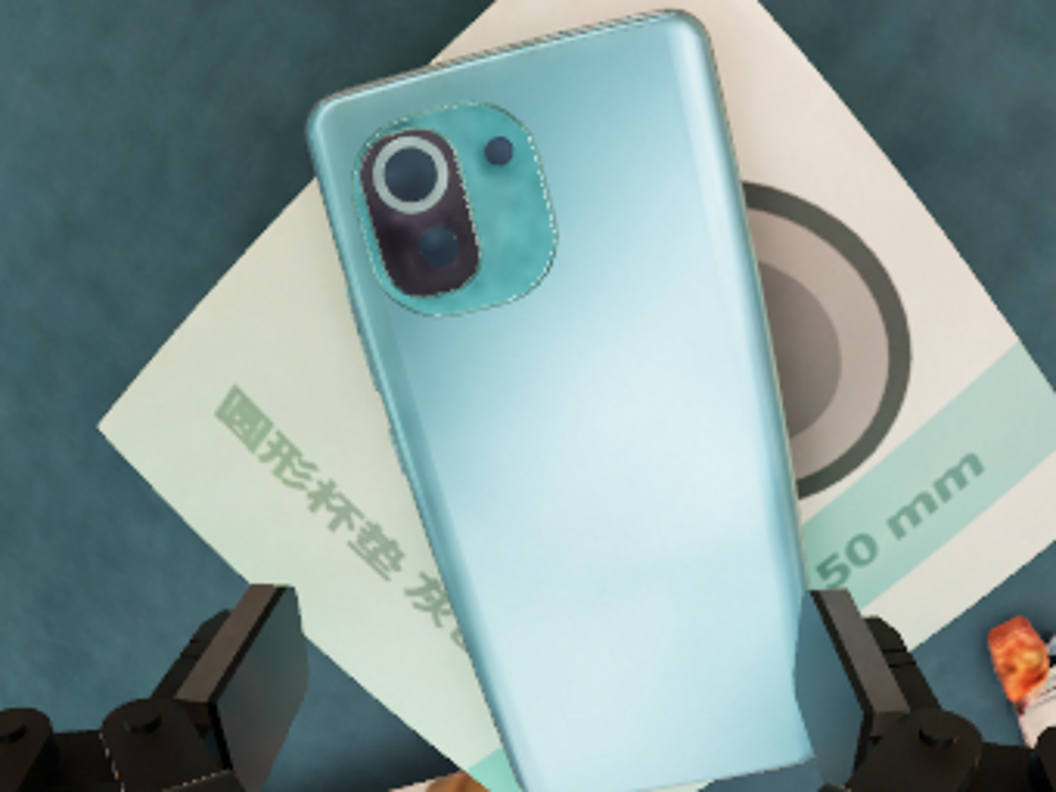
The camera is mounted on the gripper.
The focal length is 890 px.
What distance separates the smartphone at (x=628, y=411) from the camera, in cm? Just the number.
16.4
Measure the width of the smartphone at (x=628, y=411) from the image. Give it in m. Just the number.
0.073
